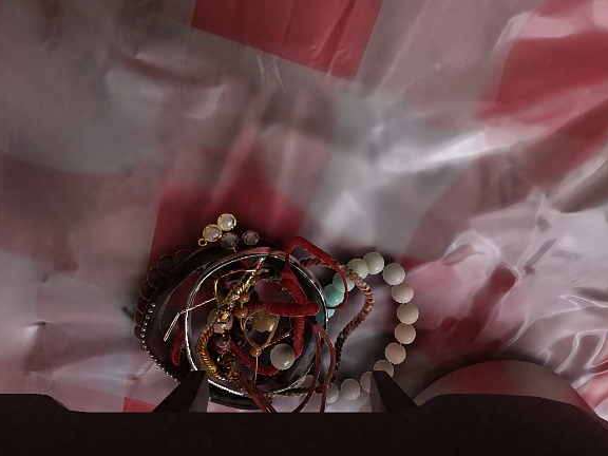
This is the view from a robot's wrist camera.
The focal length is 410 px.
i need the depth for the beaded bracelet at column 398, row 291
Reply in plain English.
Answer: It's 17.4 centimeters away.
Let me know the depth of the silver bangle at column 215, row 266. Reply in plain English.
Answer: About 15.1 centimeters.
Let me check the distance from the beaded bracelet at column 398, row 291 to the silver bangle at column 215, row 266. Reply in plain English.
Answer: I'd say 7.7 centimeters.
